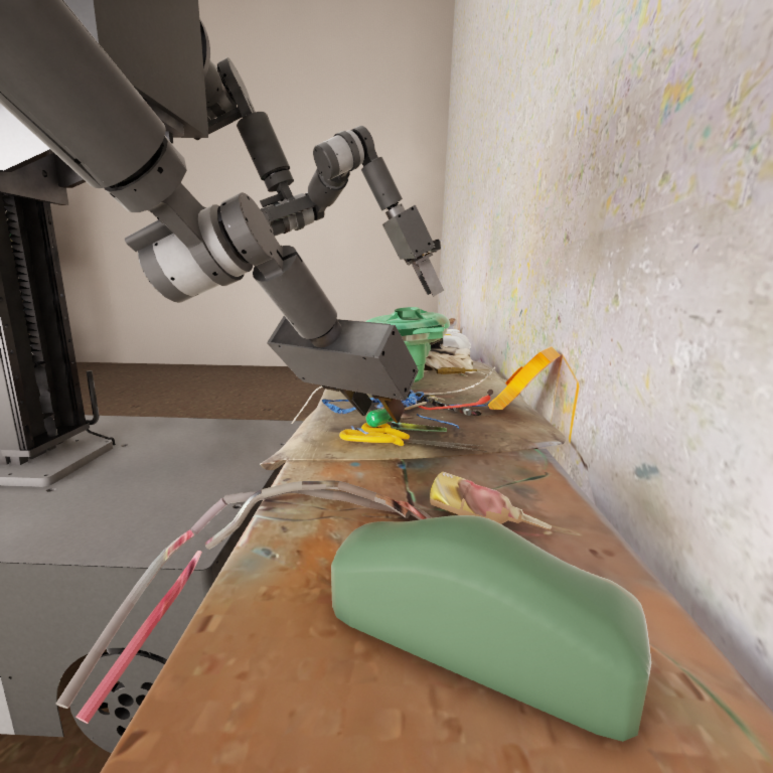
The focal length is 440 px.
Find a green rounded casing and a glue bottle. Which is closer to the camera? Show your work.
Green rounded casing: pixel (490, 587), depth ≈ 22.2 cm
Glue bottle: pixel (458, 501), depth ≈ 39.0 cm
Depths: 22.2 < 39.0
Answer: green rounded casing
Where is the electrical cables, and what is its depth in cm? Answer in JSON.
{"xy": [163, 556], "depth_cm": 37.4}
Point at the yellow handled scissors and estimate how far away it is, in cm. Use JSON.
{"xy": [394, 434], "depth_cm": 58.5}
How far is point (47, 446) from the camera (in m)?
0.74
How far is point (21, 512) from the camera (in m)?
0.63
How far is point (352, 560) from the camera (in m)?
0.27
